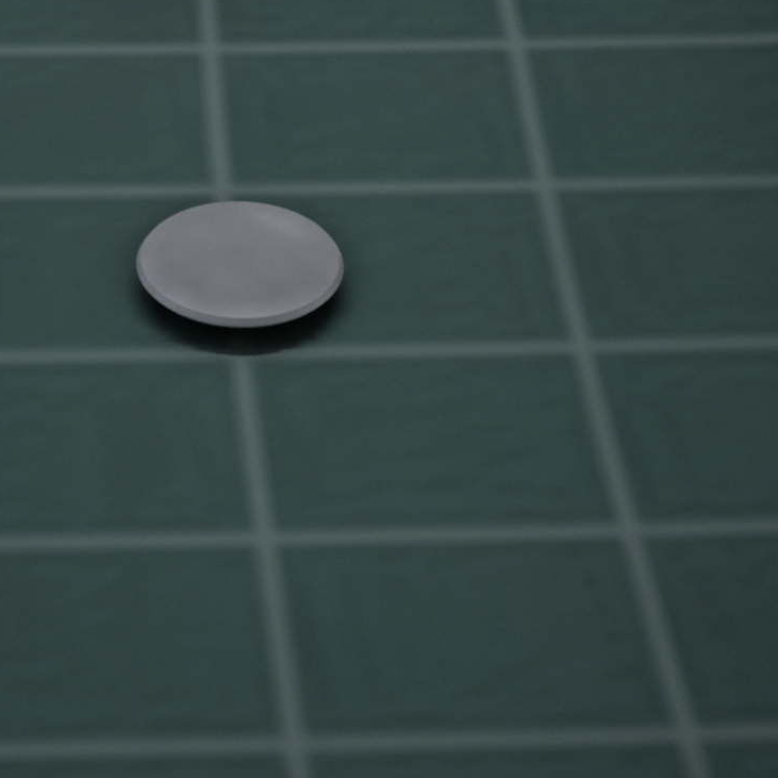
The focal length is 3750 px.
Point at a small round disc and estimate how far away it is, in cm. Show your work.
Position in the image: (201, 271)
Edges: (136, 264), (343, 264)
Size in the image = 343 - 136 = 207 px
Physical size ~ 2.9 cm
Depth = focal length * physical size / size in the image = 3750 * 2.9 / 207 = 52.5 cm
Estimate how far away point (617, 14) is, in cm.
58.3
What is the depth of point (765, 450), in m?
0.496
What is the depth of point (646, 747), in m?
0.449
